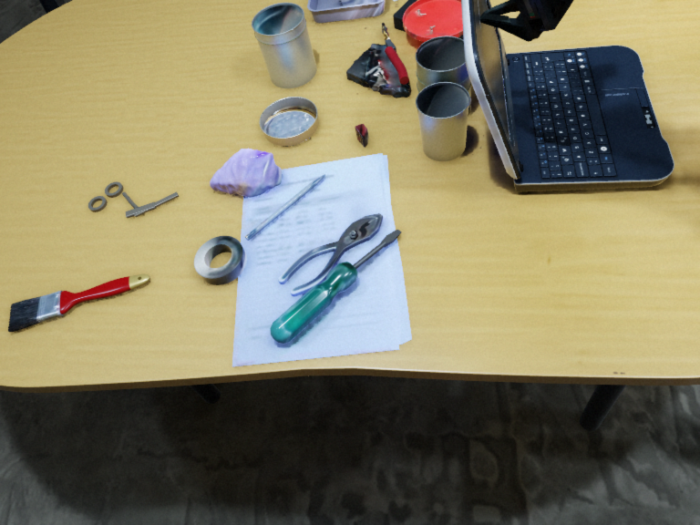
At what distance from the camera does the green handled screwdriver at <320, 301> appear?
Answer:
678 mm
Farther one, the laptop screen at <477, 46> or the pliers at <365, 227>?
Answer:
the pliers
Need depth of the open silver metal can at <271, 32> from the camera.
Answer:
938 mm
Is the camera more than 400 mm away from the open tin can at <439, 145>? Write 1 for yes and 0 for no.
Answer:
1
depth from camera for the paint brush at <42, 313>
Answer:
753 mm
How far from the camera would you say the spot at <567, 444> is?
Answer:
1281 mm
2000 mm — is the round silver tin at <283, 128> closer than that to the camera? Write 1 for yes and 0 for no.
Answer:
1
How far from the camera would you say the spot at <690, 447> is?
Answer:
1238 mm
